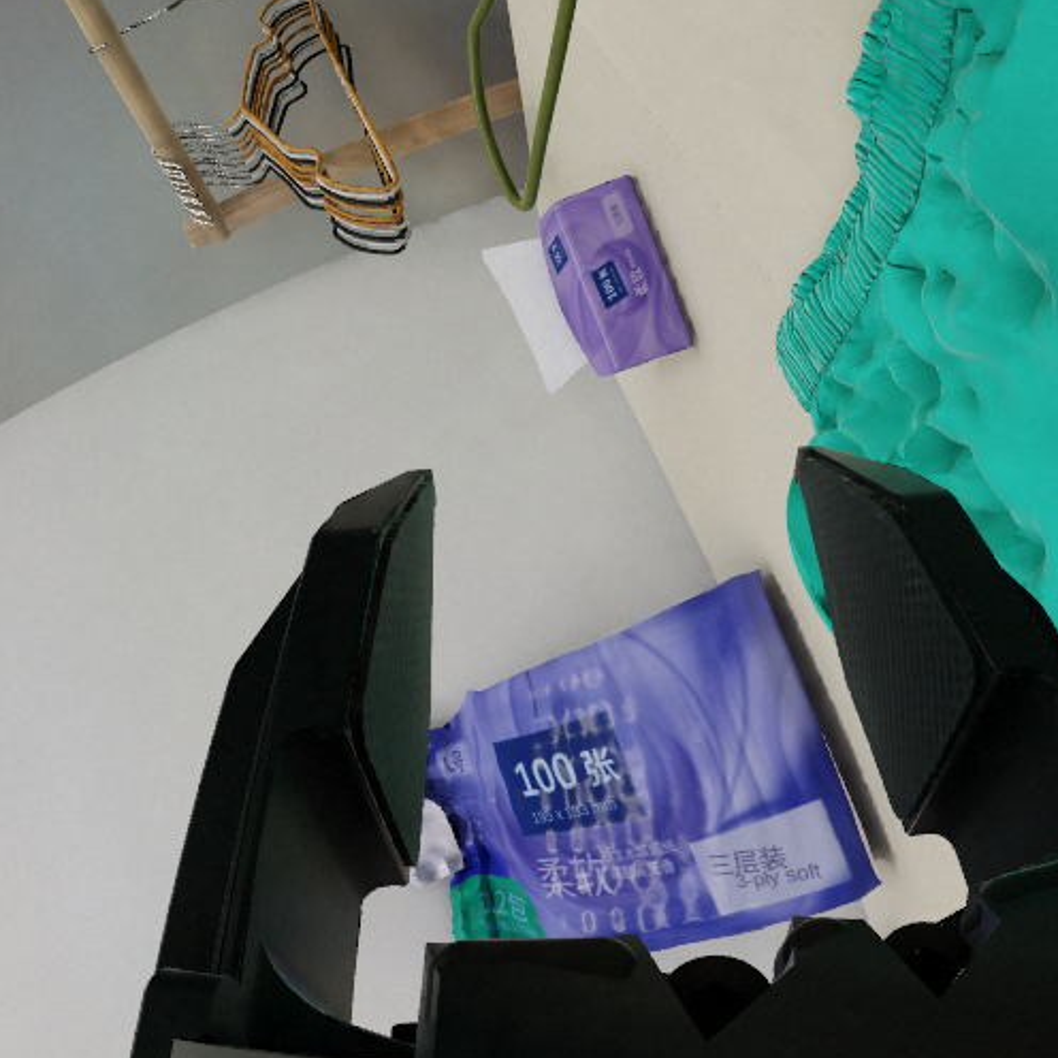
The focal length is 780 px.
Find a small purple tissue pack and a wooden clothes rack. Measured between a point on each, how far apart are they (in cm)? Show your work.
Small purple tissue pack: pixel (611, 291), depth: about 48.8 cm
Wooden clothes rack: pixel (276, 190), depth: about 68.1 cm
Offset across the image: about 33.8 cm
Depth offset = 68.1 - 48.8 = 19.3 cm
Straight-line distance = sqrt(offset across the image^2 + depth offset^2) = sqrt(33.8^2 + 19.3^2) = 38.9 cm
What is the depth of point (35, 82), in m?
0.74
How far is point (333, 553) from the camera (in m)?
0.07
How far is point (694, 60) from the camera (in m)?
0.32
